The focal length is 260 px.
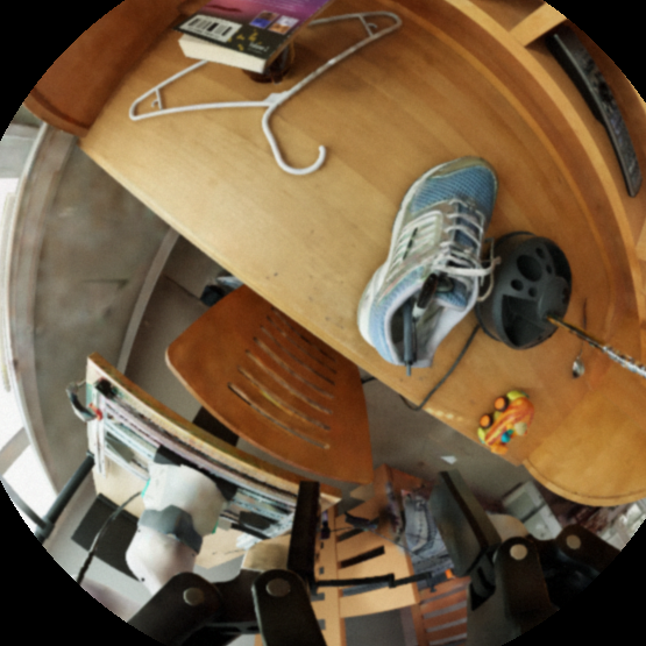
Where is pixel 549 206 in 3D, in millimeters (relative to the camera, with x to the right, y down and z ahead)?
(352, -177, 260)

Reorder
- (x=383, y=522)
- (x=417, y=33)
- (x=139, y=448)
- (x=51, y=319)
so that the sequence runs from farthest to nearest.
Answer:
(x=383, y=522)
(x=51, y=319)
(x=139, y=448)
(x=417, y=33)

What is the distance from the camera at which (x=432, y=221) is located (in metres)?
0.222

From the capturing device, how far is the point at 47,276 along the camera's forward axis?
368mm

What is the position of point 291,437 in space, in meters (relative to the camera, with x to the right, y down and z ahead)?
(-0.052, 0.184, 0.387)

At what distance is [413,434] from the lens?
1363 millimetres

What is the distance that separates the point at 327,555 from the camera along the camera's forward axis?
1189 mm

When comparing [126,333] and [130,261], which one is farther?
[126,333]

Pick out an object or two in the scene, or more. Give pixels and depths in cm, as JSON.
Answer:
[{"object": "purple paperback book", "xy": [261, 35], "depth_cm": 11.3}, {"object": "blue grey sneaker", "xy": [451, 190], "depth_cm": 21.8}, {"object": "white hanger", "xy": [281, 98], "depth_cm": 22.1}, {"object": "wooden chair", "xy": [279, 346], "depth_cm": 51.4}, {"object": "black desk lamp", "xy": [538, 270], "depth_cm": 23.0}, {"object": "orange toy car", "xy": [506, 418], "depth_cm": 34.9}]

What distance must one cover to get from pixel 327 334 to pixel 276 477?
1.091 feet

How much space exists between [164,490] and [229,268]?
398 mm

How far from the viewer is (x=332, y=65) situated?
20.7 centimetres

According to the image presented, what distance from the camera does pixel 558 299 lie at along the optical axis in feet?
0.730

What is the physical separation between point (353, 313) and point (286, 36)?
314 mm

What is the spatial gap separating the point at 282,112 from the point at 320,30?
15.1cm

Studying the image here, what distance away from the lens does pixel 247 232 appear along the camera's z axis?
28.9 cm

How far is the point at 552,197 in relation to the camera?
254 mm

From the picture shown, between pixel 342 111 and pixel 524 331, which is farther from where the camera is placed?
pixel 524 331
